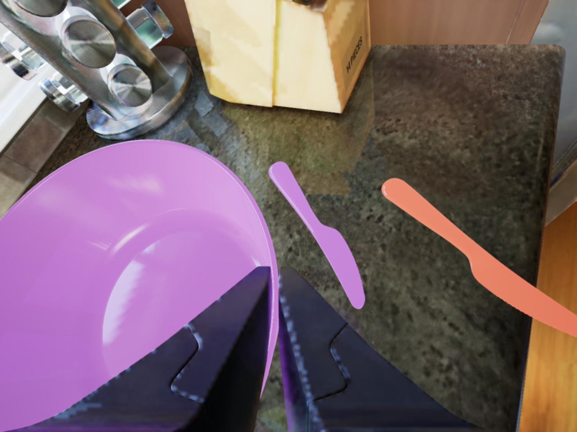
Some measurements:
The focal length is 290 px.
What distance is point (x=336, y=35) from the camera at?
26.1 centimeters.
Not the pixel distance, the real one: how far is the purple knife located at (x=324, y=238) from the orange knife located at (x=496, y=271)?
13.4 centimeters.
What is the distance between the camera and the purple knife located at (x=324, y=238)?
27.1 centimeters.
So how far away from us is the orange knife located at (x=496, y=271) in this picture?
22.0 centimeters.
Which one is closer up, point (x=264, y=317) or point (x=325, y=394)?
Point (x=325, y=394).
Range to point (x=200, y=42)?
30.8 centimeters.
Where along the depth axis is point (x=234, y=30), counting from the camera?
27.5 centimeters.
What is the distance between the camera and point (x=2, y=14)?
28.7 centimeters.
